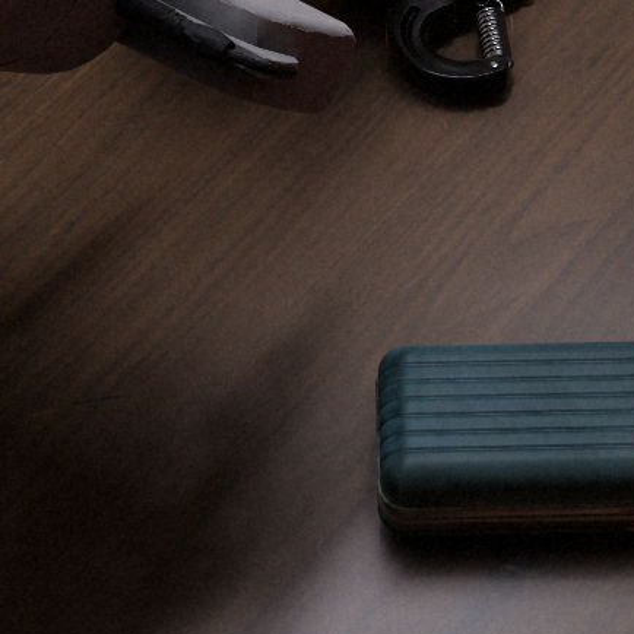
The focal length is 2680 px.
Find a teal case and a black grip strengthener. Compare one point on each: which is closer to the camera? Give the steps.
Teal case: at (586, 440), depth ≈ 109.2 cm
Black grip strengthener: at (433, 16), depth ≈ 126.5 cm
Depths: 109.2 < 126.5
Closer: teal case
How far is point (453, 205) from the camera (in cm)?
122.3
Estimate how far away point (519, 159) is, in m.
1.240
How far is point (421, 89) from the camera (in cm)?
125.6
